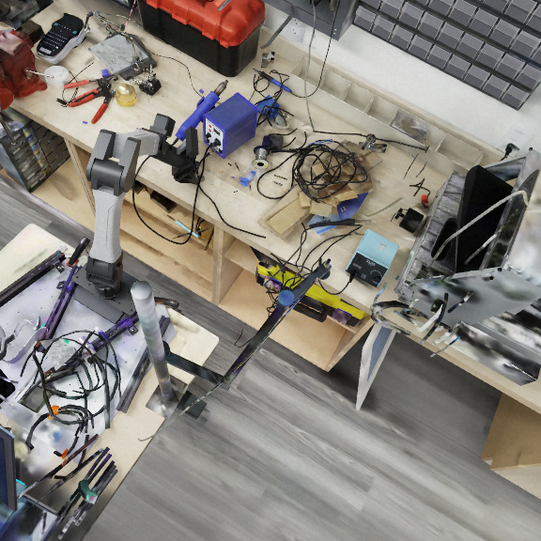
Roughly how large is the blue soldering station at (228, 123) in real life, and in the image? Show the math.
Real size: about 20.9 cm
Opposite edges: (203, 142), (253, 105)
Size in pixels = sqrt((253 - 203)^2 + (142 - 105)^2) = 62 px
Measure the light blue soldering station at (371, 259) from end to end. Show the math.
Real size: about 14.7 cm
Opposite edges: (361, 279), (384, 237)
Size in pixels = sqrt((384 - 361)^2 + (279 - 237)^2) = 48 px
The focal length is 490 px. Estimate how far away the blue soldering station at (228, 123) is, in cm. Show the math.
Distance = focal length * real size / size in pixels = 490 * 20.9 / 62 = 165.2 cm
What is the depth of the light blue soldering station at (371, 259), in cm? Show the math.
Distance = focal length * real size / size in pixels = 490 * 14.7 / 48 = 150.1 cm
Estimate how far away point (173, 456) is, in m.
2.07
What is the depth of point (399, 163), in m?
1.74
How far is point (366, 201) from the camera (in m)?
1.64
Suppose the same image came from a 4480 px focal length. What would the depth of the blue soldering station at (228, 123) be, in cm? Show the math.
Distance = focal length * real size / size in pixels = 4480 * 20.9 / 62 = 1510.2 cm
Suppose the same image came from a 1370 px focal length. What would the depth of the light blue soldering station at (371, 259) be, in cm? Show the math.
Distance = focal length * real size / size in pixels = 1370 * 14.7 / 48 = 419.6 cm
